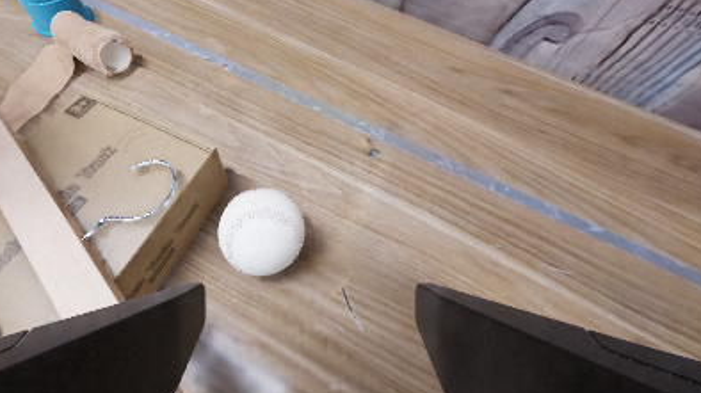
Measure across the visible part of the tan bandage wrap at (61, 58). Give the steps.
Real span ≈ 14.1 cm
Endpoints: (8, 87), (114, 30)
Span in pixels = √((114 - 8)² + (87 - 30)²) = 120 px
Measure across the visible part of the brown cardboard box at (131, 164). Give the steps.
Real span ≈ 17.3 cm
Endpoints: (83, 90), (186, 248)
Span in pixels = √((186 - 83)² + (248 - 90)²) = 189 px
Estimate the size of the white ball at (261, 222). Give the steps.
Real span ≈ 6.8 cm
Endpoints: (261, 188), (261, 275)
Span in pixels = 275 - 188 = 87 px
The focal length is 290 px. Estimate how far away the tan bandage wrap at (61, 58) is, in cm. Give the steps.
Distance = focal length × real span / span in pixels = 290 × 14.1 / 120 = 34.1 cm
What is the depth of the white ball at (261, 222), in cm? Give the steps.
Distance = focal length × real span / span in pixels = 290 × 6.8 / 87 = 22.7 cm
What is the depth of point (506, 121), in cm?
39.1
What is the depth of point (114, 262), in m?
0.20
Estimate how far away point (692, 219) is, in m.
0.34
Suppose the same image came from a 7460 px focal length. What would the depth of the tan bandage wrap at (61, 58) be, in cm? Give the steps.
Distance = focal length × real span / span in pixels = 7460 × 14.1 / 120 = 876.5 cm
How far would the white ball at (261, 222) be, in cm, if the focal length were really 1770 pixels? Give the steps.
Distance = focal length × real span / span in pixels = 1770 × 6.8 / 87 = 138.3 cm
